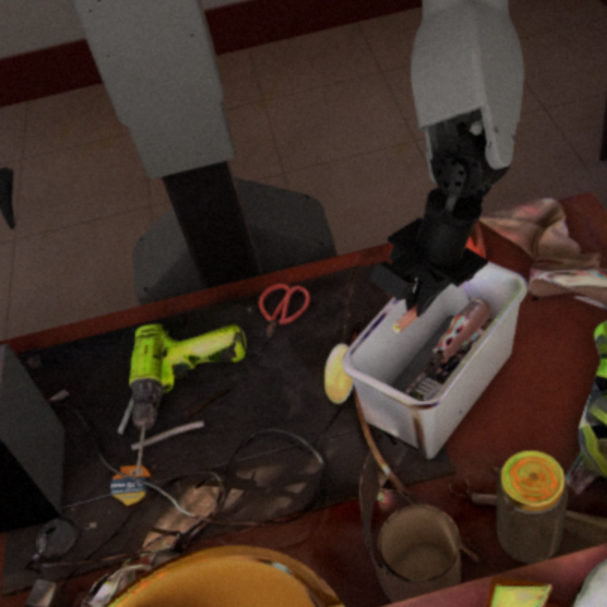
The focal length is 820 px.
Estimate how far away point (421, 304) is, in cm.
97.8
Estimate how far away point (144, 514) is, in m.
1.08
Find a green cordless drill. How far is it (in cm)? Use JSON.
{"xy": [155, 346], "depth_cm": 121.3}
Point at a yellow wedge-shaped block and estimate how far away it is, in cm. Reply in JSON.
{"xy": [525, 604], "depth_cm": 70.0}
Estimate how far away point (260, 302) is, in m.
1.30
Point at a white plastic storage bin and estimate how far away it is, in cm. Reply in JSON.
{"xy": [475, 371], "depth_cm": 105.8}
